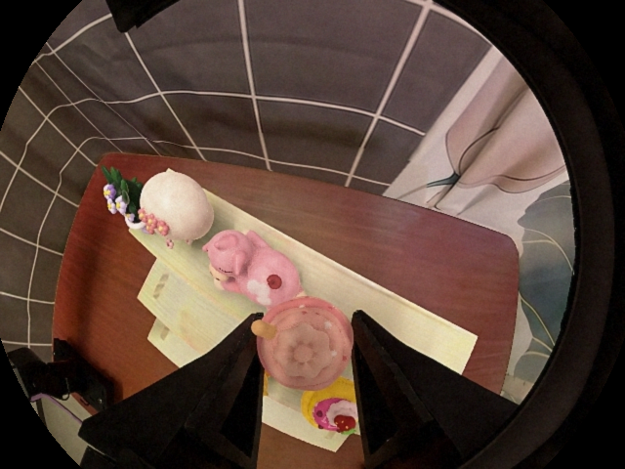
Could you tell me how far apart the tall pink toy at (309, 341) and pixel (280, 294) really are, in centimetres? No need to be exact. Around 7 centimetres.
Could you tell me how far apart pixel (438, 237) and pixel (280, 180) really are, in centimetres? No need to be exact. Around 27 centimetres.
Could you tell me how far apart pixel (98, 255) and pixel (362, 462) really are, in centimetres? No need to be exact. Around 60 centimetres.
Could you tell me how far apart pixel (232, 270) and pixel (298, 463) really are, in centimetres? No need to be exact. Around 35 centimetres.
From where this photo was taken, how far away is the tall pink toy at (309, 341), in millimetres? Around 57 millimetres.
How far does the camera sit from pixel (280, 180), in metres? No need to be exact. Around 0.35 metres.
